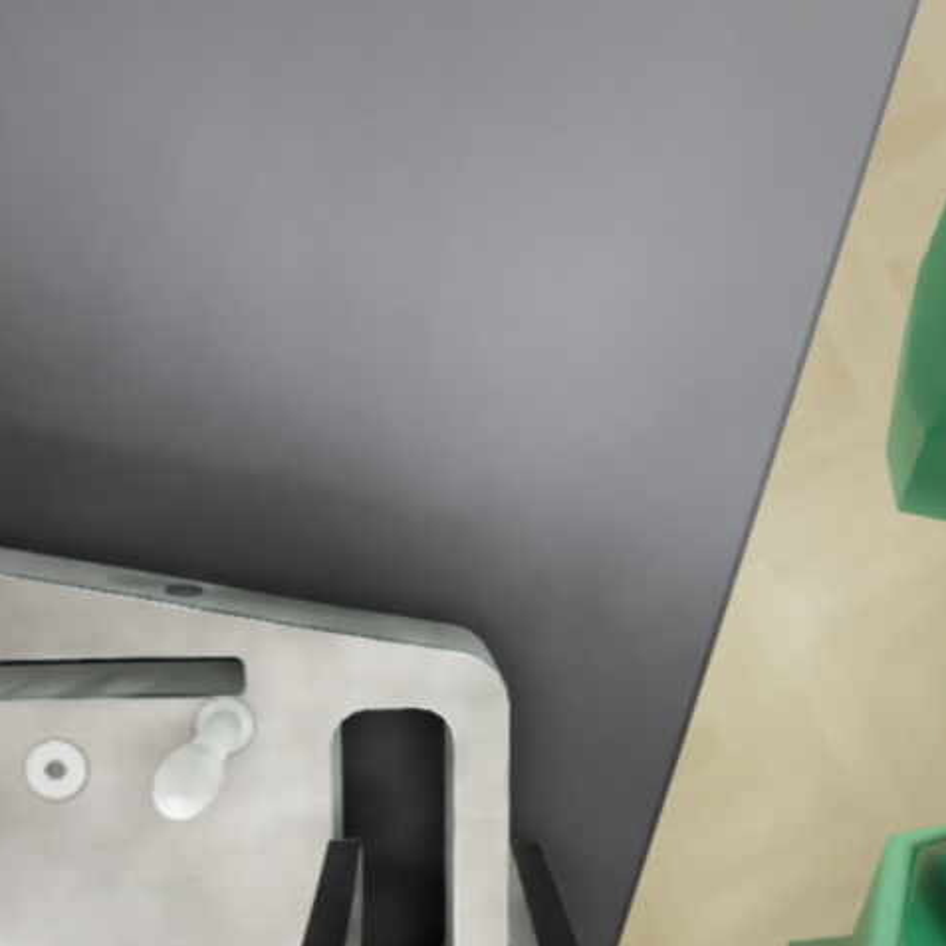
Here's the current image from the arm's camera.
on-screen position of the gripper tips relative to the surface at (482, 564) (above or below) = below
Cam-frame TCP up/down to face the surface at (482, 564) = up
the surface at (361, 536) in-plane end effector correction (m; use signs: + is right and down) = -0.02, -0.07
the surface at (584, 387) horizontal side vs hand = right
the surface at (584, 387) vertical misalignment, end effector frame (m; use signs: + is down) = -0.12
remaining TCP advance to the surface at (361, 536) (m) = 0.03
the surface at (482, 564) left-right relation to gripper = right
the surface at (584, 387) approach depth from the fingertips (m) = 0.03
